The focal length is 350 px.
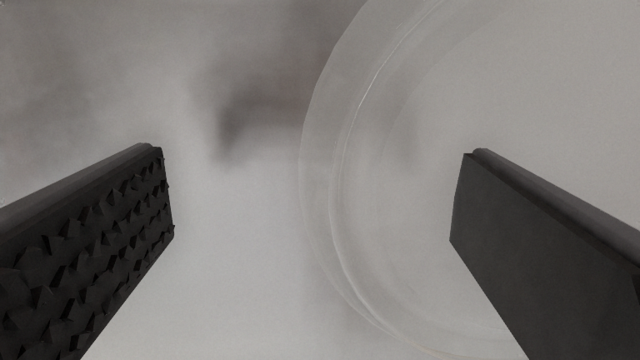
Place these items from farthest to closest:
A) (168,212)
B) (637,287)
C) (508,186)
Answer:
(168,212) > (508,186) > (637,287)

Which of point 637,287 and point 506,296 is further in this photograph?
point 506,296

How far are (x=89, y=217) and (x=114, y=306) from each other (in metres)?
0.018

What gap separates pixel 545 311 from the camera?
53mm

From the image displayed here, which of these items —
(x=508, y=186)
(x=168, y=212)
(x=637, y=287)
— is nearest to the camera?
(x=637, y=287)

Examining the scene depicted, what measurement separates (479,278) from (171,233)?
0.240 ft

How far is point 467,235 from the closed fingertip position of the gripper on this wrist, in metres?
0.038

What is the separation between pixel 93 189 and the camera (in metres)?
0.059

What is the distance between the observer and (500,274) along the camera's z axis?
0.218 ft

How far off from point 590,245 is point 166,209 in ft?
0.272

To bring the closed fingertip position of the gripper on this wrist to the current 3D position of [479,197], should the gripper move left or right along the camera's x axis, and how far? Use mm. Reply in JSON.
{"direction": "right", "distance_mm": 36}

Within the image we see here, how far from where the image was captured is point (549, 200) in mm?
57

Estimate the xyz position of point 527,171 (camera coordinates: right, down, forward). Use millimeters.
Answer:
(40, -2, 68)

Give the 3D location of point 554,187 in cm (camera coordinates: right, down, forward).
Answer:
(4.0, 0.1, 6.0)

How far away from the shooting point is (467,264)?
8.1 cm

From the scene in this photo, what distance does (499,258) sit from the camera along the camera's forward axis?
0.067 m

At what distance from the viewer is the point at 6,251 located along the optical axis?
0.139ft

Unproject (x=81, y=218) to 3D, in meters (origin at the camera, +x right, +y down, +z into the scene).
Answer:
(-0.038, 0.006, 0.055)

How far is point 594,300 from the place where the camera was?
0.144ft

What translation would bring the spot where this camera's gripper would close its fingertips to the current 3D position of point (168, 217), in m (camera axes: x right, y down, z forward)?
(-0.036, 0.006, 0.000)

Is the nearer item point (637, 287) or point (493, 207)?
point (637, 287)

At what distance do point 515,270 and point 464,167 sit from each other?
0.029 metres

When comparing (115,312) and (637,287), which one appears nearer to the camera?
(637,287)

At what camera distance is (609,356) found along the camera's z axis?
0.138 ft

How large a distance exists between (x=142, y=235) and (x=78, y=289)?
20 millimetres
